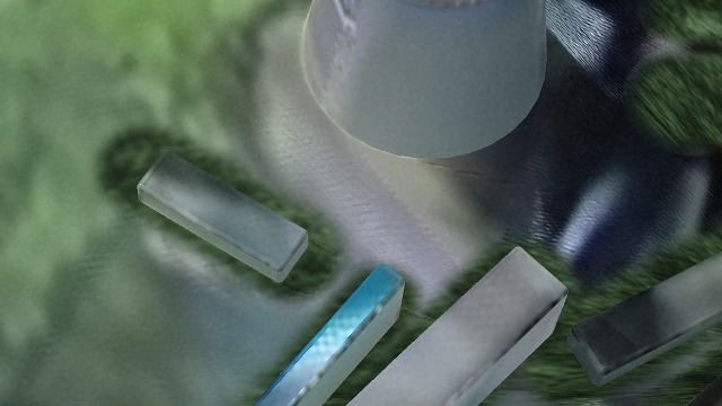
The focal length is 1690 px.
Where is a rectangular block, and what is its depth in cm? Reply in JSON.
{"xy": [484, 352], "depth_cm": 34.6}
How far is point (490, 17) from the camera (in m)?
0.357
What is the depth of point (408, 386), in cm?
34.2
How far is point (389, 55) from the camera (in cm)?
36.7
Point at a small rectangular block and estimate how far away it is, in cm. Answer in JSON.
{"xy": [299, 387], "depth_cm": 34.4}
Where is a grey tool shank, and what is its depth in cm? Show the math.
Pixel: (686, 311)
Opposite edges: (641, 292), (671, 349)
Size in pixels = sqrt((671 - 641)**2 + (349 - 292)**2) = 64 px
Physical size ~ 1.4 cm
Depth = focal length * physical size / size in pixels = 1690 * 1.4 / 64 = 37.0 cm
